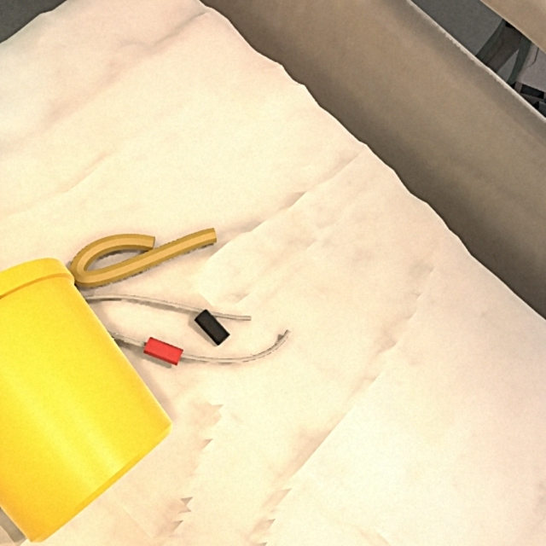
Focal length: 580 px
How far is the small black block at column 216, row 333 to the spot at column 180, row 206? 12.6 centimetres
Work out how far the small red block at column 150, row 348 is from the camera's viewpoint. 45.7 centimetres
Estimate the distance from the camera to the mustard brown bent rod at column 119, row 243. 48.0 centimetres
Estimate how far from the lens the spot at column 283, row 130 is. 57.3 centimetres
Tell me the distance from the viewpoint to the small black block at column 216, row 333. 47.2 centimetres
